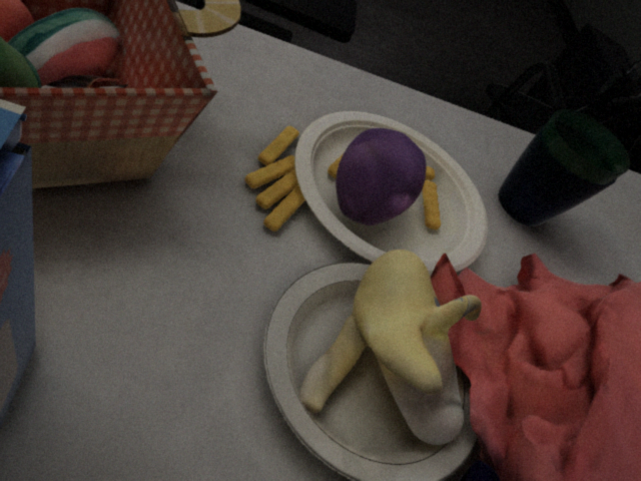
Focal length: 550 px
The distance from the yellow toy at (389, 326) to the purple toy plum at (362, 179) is 12.4 cm.
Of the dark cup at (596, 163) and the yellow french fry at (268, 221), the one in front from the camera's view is the yellow french fry.
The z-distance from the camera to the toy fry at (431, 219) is 46.7 cm.
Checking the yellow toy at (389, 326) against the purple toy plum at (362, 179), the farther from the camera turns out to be the purple toy plum.
